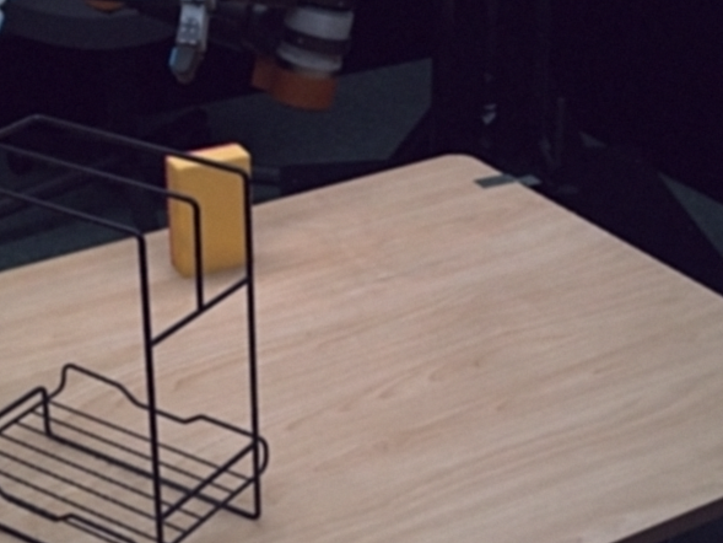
State how much farther from the camera the point at (419, 392) is than the black wire rack at (254, 401). Give it in m.
0.20 m
So how far away from us is the point at (58, 241) in this picture? Give it in m.
2.95 m
Is the point at (702, 17) farther from the camera than the point at (562, 294), or is it the other way around?
The point at (702, 17)
What is the distance between the camera and the point at (638, 15)? Give it in m.
3.16 m
